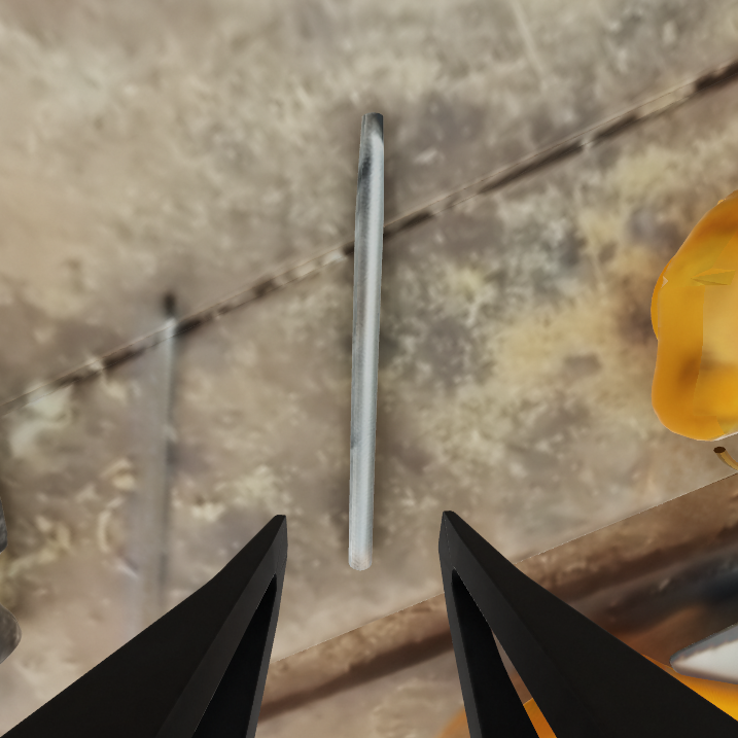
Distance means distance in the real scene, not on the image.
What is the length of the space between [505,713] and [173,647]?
0.222 feet

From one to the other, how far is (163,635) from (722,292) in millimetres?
133

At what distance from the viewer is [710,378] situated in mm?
93

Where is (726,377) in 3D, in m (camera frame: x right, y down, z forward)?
(0.088, 0.002, 0.091)

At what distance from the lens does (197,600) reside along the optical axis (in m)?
0.07

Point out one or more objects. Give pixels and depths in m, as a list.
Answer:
- thin steel rod (374, 211): 0.107 m

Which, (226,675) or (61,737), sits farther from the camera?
(226,675)

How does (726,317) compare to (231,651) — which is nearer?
(231,651)

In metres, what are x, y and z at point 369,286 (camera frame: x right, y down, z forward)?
(0.000, -0.025, 0.111)

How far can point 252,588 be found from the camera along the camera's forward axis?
0.243ft

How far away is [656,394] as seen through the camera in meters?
0.11

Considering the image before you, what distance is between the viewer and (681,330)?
0.320 ft

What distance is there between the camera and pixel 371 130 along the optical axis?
104 mm

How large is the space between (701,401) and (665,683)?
0.07 meters

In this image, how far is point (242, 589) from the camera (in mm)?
69

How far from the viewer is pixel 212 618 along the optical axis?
0.06 metres

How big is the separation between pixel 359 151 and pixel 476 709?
139mm
